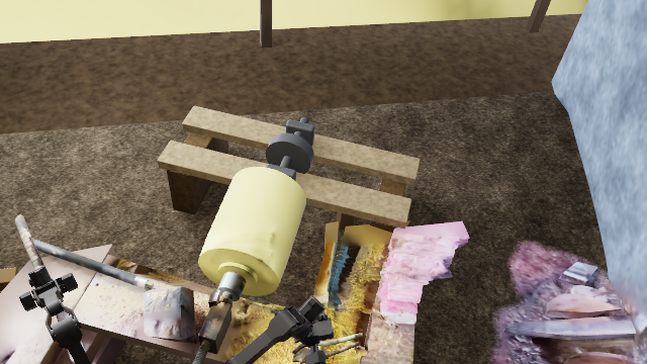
Q1. need width of the rough block at 172,304
Report lengths in m. Leave out the unit.
A1. 0.18

